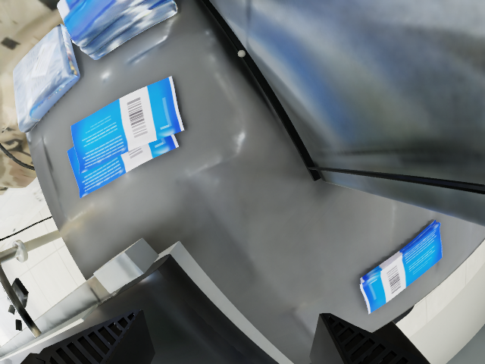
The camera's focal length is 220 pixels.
How long is a straight line from the fingertips to the spot at (322,54)? 12.7 cm
Which way should the end effector shift to line up with the pale pack at (51,53), left or right? Left
What is the Euclidean distance from the gripper fingertips to the spot at (137,158)? 16.7 cm
Need depth of the pale pack at (51,53) from the camera. 16.2 cm
What's the left-right and up-down distance between where the gripper is pointing and the spot at (91,192)? Left: 15.0 cm; up: 4.4 cm
